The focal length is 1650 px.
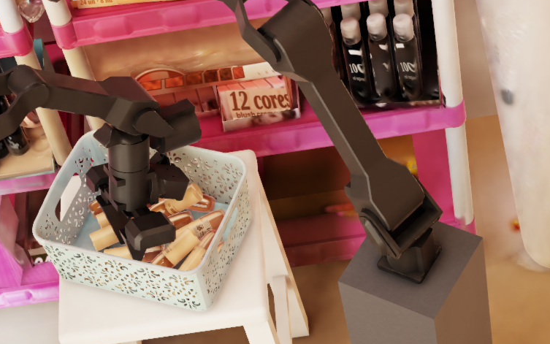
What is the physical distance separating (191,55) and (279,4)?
22.5 cm

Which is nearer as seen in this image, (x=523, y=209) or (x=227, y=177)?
(x=227, y=177)

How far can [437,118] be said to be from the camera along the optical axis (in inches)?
101.07

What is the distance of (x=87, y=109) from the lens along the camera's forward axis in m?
2.139

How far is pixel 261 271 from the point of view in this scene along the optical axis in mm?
2336

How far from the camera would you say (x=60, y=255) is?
2.307 meters

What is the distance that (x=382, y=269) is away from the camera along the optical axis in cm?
214.1

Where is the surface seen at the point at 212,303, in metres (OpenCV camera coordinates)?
(-0.088, 0.184, 2.301)

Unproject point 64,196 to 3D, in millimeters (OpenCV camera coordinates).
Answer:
(-316, 36, 2474)

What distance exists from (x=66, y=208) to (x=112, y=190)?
19.8cm

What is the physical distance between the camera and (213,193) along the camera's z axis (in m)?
2.401

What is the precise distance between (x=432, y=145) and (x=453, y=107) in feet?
1.212

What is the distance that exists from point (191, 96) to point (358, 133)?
1.958 ft

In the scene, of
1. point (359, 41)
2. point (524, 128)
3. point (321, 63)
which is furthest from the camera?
point (524, 128)

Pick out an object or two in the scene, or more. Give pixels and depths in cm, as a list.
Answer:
- pale mint-green basket [239,194]: 230.5 cm
- carton [20,242]: 284.1 cm
- white stool [125,329]: 230.9 cm
- black bottle [405,50]: 247.7 cm
- small box [242,96]: 253.9 cm

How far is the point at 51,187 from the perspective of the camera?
2337mm

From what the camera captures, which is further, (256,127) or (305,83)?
(256,127)

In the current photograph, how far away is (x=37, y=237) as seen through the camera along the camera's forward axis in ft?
7.495
